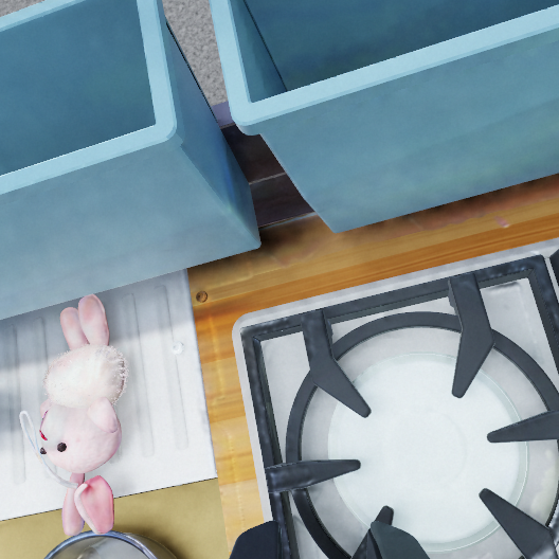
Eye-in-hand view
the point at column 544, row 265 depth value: 242 millimetres
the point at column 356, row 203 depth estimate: 200 millimetres
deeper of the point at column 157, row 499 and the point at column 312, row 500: the point at column 157, row 499
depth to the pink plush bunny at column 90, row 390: 270 millimetres
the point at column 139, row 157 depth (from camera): 135 millimetres
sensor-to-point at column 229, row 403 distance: 282 millimetres
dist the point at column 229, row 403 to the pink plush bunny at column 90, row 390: 65 millimetres
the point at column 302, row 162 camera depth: 156 millimetres
